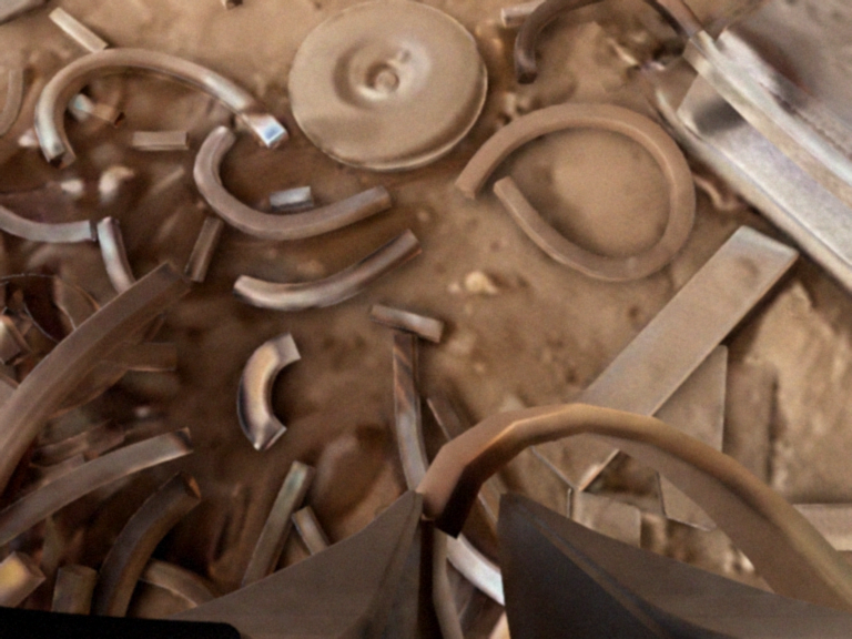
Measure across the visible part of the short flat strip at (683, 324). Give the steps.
Physical size ≈ 2.6 cm
Edges: (664, 306), (712, 351)
Apparent size = √((712 − 664)² + (351 − 306)²) = 66 px
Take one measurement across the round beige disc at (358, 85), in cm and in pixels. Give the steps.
Physical size ≈ 9.6 cm
Edges: (288, 85), (487, 85)
Apparent size = 487 − 288 = 199 px
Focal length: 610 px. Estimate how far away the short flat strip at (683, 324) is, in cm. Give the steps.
Depth = focal length × physical size ÷ apparent size = 610 × 2.6 ÷ 66 = 24.0 cm
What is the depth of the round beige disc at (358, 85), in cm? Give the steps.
Depth = focal length × physical size ÷ apparent size = 610 × 9.6 ÷ 199 = 29.4 cm
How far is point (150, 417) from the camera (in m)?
0.258
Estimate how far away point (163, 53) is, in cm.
30.2
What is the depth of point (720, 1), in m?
0.320
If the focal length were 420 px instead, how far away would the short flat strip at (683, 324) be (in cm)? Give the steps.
Depth = focal length × physical size ÷ apparent size = 420 × 2.6 ÷ 66 = 16.5 cm
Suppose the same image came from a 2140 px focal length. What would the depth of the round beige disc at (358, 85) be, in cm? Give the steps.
Depth = focal length × physical size ÷ apparent size = 2140 × 9.6 ÷ 199 = 103.2 cm
